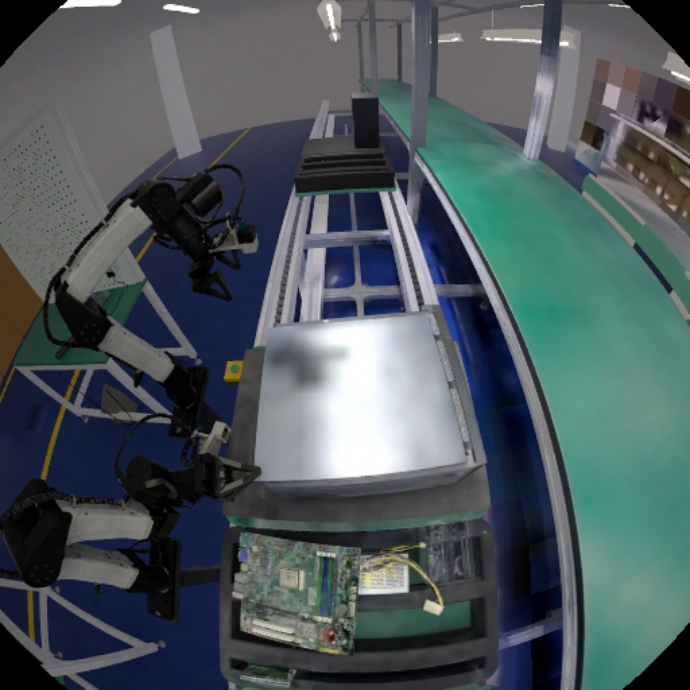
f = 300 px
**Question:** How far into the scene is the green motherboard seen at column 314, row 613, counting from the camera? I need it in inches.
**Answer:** 17 inches

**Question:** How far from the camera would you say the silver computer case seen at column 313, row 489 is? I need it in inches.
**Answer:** 19 inches

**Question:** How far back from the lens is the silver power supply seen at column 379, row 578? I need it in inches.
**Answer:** 18 inches

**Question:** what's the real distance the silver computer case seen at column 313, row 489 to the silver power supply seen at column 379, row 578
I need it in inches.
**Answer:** 9 inches

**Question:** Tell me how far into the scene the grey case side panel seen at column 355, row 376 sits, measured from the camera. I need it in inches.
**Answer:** 22 inches

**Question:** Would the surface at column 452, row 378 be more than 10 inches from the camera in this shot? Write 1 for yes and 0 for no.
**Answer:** 1

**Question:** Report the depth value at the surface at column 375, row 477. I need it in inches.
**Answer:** 18 inches

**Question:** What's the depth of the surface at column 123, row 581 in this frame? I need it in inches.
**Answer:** 12 inches

